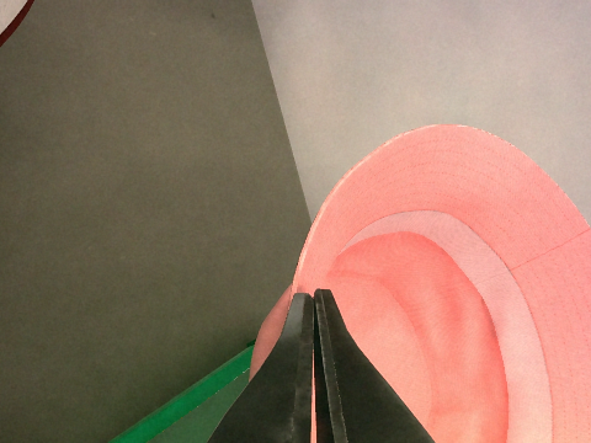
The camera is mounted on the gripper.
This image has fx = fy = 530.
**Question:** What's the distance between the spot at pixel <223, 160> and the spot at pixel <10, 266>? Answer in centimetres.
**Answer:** Roughly 24.5 cm.

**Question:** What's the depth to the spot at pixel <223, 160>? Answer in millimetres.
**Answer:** Roughly 560 mm.

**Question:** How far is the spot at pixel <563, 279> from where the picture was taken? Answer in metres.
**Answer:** Roughly 0.308 m.

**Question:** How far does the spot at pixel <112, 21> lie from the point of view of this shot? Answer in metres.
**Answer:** Roughly 0.505 m.

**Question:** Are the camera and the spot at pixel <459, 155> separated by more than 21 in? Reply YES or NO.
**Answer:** NO.

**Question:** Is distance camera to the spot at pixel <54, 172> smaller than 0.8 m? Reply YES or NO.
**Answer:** YES.

